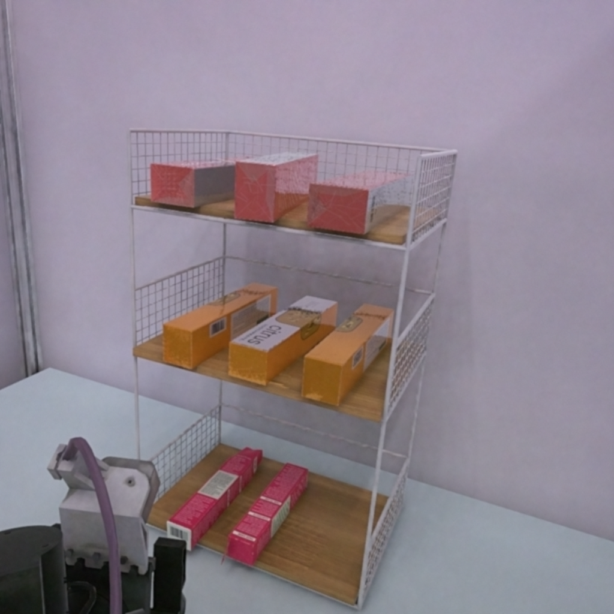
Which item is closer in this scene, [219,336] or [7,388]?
[219,336]

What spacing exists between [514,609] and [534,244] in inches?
16.79

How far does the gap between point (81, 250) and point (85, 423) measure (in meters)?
0.307

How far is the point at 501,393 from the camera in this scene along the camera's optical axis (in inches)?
29.40

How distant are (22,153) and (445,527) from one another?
0.929 m

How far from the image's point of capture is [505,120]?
2.149 ft

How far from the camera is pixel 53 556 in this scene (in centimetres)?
29.7

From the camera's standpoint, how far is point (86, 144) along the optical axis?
91.9cm

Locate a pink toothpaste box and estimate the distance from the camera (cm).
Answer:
[283, 496], 70.7 cm

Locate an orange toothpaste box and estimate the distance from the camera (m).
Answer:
(328, 378), 0.521 m

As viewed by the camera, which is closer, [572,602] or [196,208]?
[196,208]

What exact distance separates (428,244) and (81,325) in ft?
2.225

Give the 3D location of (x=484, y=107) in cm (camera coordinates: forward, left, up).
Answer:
(66.1, -21.4, 24.1)

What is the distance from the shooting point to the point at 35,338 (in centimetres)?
108.9

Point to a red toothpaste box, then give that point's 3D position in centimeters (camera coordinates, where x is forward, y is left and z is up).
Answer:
(340, 207), at (46.8, -2.8, 8.5)

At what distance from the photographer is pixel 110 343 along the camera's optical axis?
1.023m

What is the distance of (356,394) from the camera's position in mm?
552

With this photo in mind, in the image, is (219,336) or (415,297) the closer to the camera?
(219,336)

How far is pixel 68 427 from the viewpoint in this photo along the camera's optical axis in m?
0.906

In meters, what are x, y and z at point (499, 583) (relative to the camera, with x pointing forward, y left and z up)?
(0.655, -0.230, -0.330)
